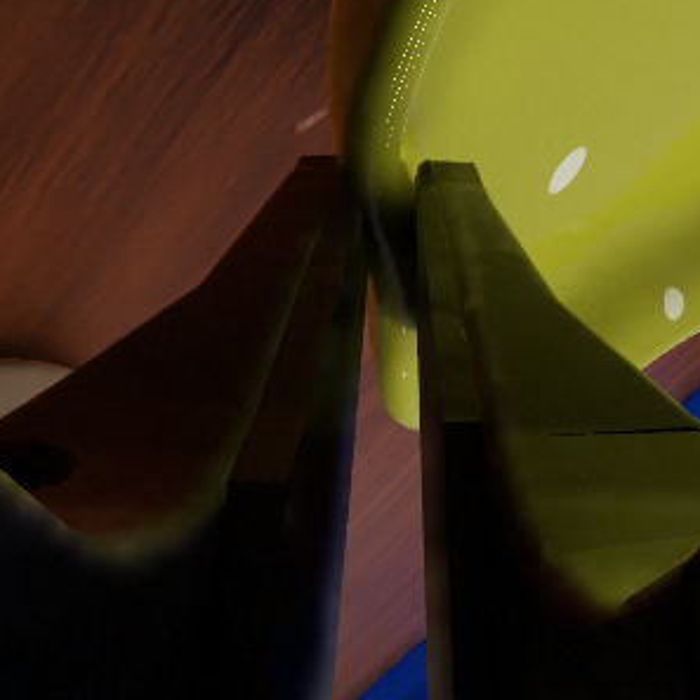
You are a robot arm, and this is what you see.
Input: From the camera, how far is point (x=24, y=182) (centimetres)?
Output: Roughly 22 cm
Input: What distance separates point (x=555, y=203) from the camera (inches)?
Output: Roughly 8 in
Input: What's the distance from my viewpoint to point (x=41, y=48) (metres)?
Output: Roughly 0.19 m
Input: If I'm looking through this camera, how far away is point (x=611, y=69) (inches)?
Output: Roughly 7 in
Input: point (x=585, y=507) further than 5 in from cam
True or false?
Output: False
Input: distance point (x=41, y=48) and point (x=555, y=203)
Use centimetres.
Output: Roughly 7 cm
